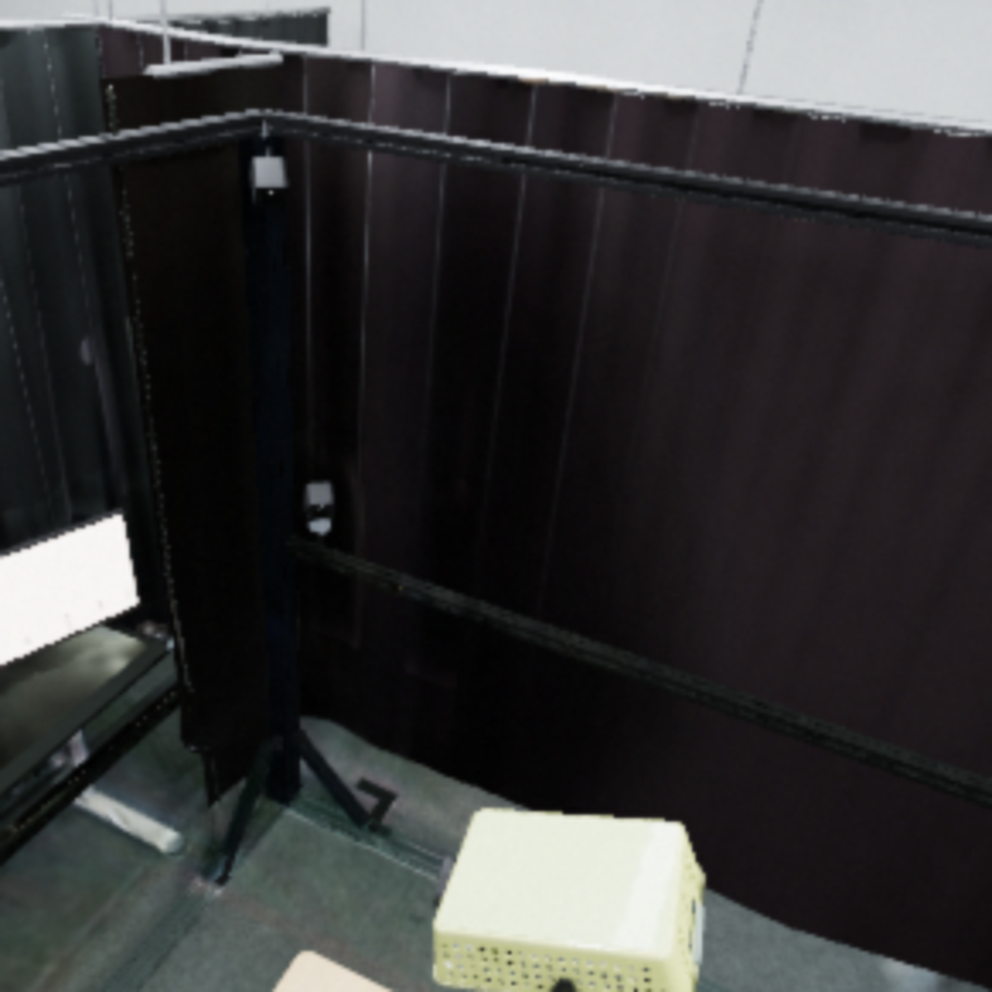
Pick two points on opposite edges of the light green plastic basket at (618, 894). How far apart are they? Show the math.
True span ≈ 29.4 cm
Edges: (446, 890), (701, 924)
Apparent span = √((701 - 446)² + (924 - 890)²) = 257 px
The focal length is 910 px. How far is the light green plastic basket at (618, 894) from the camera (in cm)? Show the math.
Depth = focal length · true span / apparent span = 910 · 29.4 / 257 = 104.1 cm
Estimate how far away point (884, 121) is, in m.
1.63
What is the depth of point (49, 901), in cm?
253.2
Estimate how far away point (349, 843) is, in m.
2.75
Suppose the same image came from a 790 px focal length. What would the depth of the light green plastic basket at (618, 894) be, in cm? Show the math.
Depth = focal length · true span / apparent span = 790 · 29.4 / 257 = 90.4 cm
